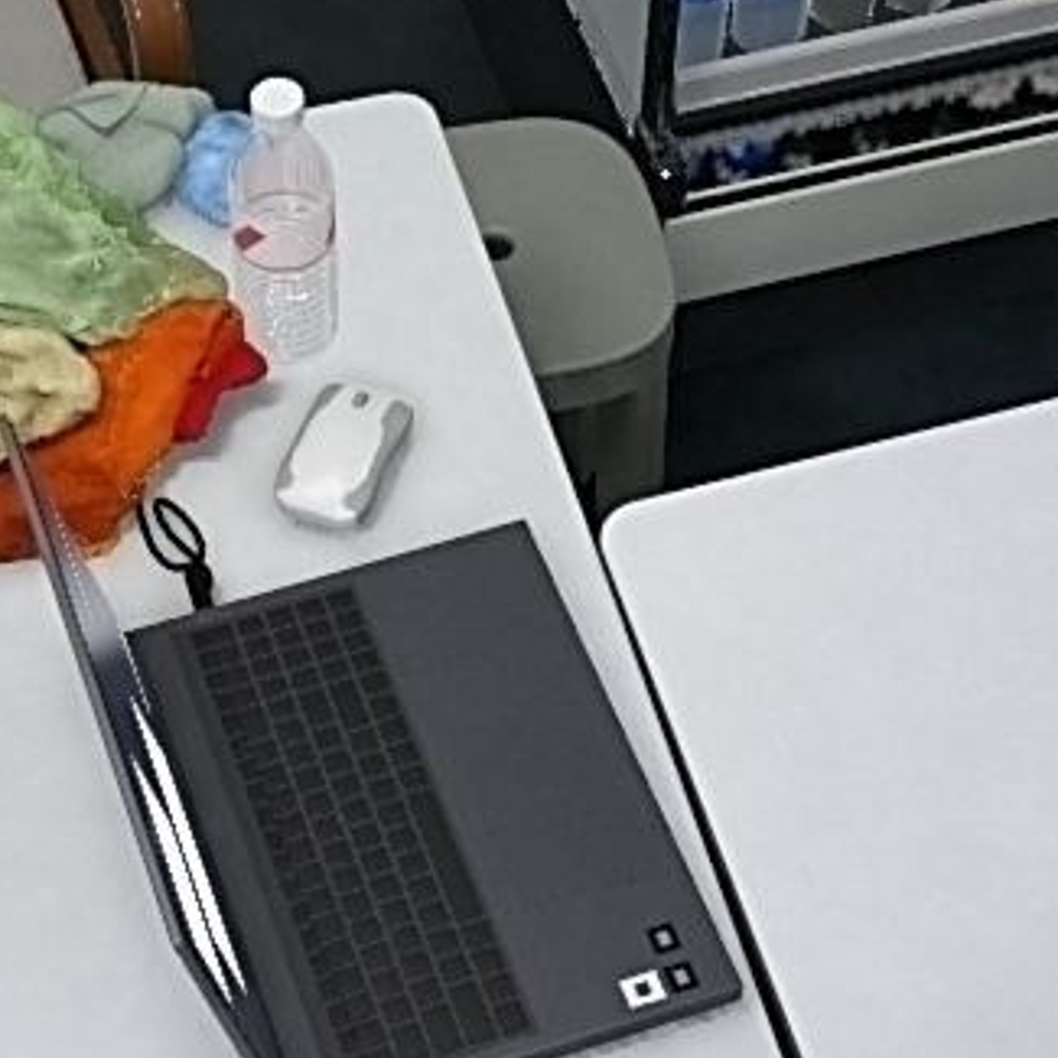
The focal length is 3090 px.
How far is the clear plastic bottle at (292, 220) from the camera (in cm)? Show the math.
Physical size: about 6.3 cm
Edge pixels: (231, 223), (335, 218)
Size in pixels = sqrt((335 - 231)^2 + (223 - 218)^2) = 104 px
Depth = focal length * physical size / size in pixels = 3090 * 6.3 / 104 = 187.2 cm
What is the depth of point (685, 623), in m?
1.81
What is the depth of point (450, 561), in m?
1.83
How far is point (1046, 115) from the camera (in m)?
2.68
